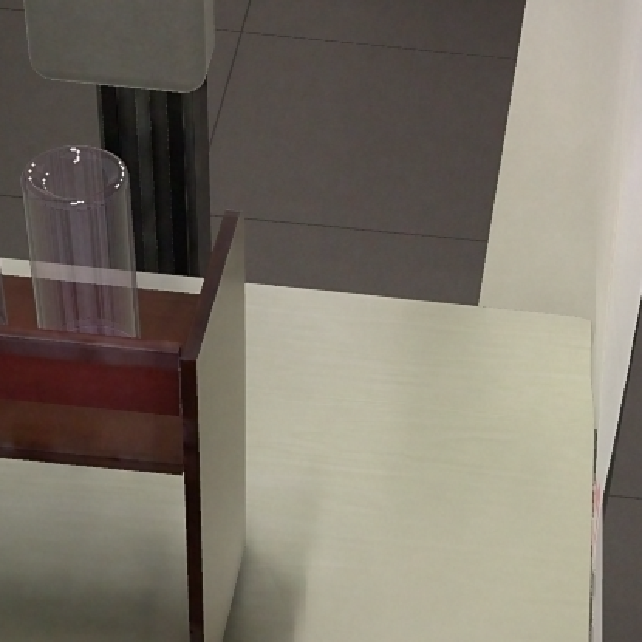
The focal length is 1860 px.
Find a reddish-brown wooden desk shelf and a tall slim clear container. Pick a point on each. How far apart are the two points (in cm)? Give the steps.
Reddish-brown wooden desk shelf: at (78, 389), depth ≈ 126.0 cm
Tall slim clear container: at (68, 269), depth ≈ 125.6 cm
Gap across the image ≈ 8.1 cm
Depth gap = 126.0 - 125.6 = 0.4 cm
Straight-line distance = sqrt(gap across the image^2 + depth gap^2) = sqrt(8.1^2 + 0.4^2) = 8.1 cm
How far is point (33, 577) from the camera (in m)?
1.58
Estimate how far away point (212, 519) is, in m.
1.40
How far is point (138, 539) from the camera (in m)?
1.62
